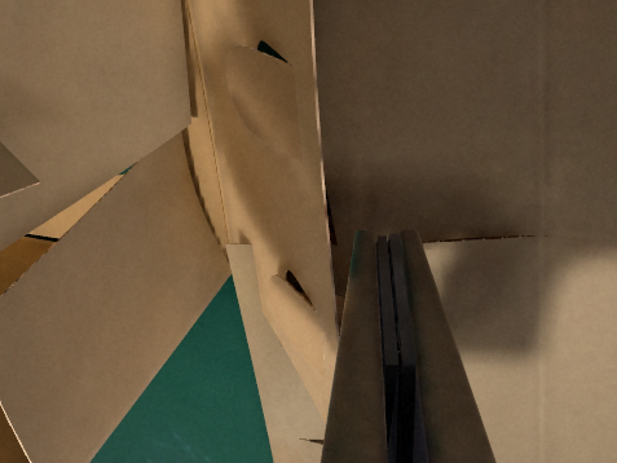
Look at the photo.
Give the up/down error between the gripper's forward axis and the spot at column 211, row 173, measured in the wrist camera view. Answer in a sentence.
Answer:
That's 0.1 inches up, gripper frame.
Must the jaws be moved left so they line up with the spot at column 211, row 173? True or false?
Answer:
True.
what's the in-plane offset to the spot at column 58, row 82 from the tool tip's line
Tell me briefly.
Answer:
2.7 inches to the left and 1.6 inches up, roughly.
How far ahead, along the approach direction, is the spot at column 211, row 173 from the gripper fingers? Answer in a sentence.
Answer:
That'd be 2.7 inches.
